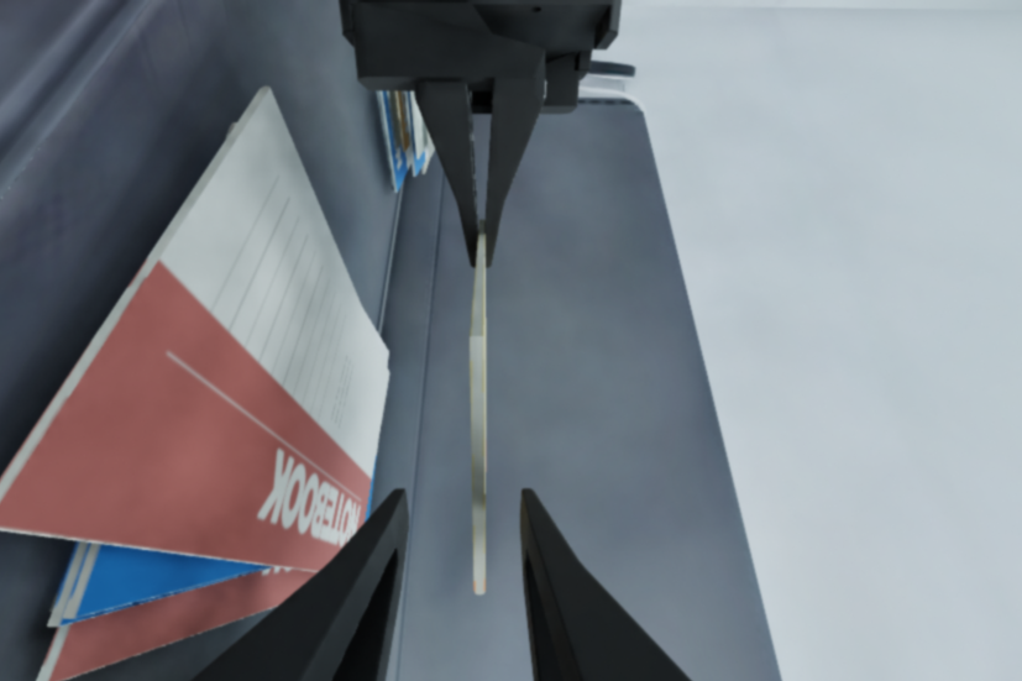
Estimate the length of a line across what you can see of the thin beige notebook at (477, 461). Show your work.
Physical span ≈ 12.9 cm
Opposite edges: (477, 242), (477, 594)
Span in pixels = 594 − 242 = 352 px
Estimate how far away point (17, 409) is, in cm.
9.6
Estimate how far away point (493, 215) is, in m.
0.17
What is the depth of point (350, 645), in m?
0.09
